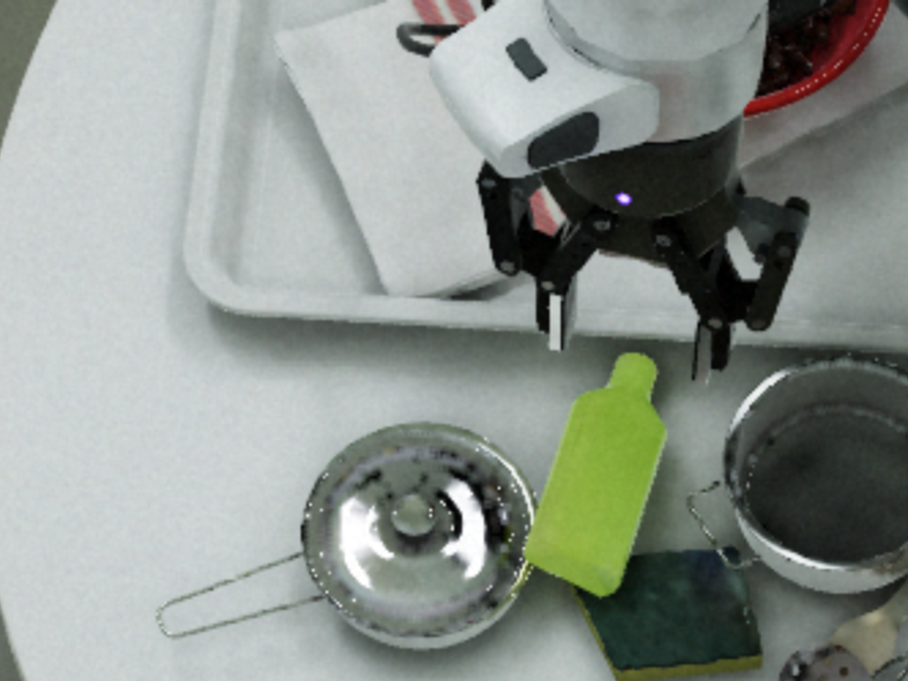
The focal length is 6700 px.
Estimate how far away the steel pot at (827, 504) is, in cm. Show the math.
Physical size: about 10.1 cm
Edge pixels: (804, 584), (855, 355)
Size in the image = sqrt((855 - 804)^2 + (584 - 355)^2) = 235 px
Distance from the camera = focal length * physical size / size in the image = 6700 * 10.1 / 235 = 288.0 cm
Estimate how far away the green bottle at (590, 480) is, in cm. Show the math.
Physical size: about 4.3 cm
Edge pixels: (551, 467), (648, 500)
Size in the image = sqrt((648 - 551)^2 + (500 - 467)^2) = 102 px
Distance from the camera = focal length * physical size / size in the image = 6700 * 4.3 / 102 = 282.5 cm
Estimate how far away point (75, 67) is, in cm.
294.6
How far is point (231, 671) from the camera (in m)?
2.83
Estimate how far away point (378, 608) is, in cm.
280.3
